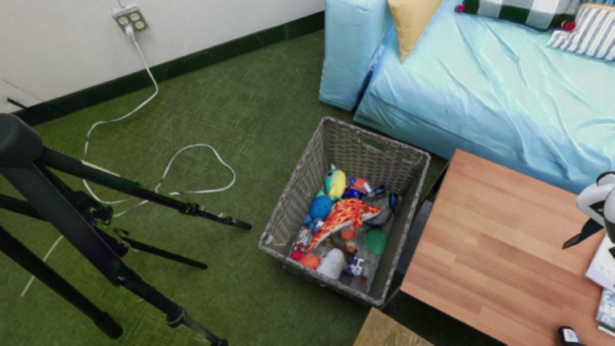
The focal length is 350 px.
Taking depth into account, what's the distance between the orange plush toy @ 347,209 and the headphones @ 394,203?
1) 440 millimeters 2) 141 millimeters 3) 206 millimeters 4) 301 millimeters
3
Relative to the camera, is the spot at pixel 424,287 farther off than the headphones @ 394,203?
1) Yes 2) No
2
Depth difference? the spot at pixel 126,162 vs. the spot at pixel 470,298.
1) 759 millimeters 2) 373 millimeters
1
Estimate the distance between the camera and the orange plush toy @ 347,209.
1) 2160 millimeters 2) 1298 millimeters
2
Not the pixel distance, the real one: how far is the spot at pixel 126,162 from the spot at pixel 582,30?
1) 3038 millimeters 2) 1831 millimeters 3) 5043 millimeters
2
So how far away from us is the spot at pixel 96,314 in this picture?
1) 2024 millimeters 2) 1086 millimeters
2
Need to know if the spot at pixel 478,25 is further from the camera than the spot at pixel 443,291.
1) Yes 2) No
1
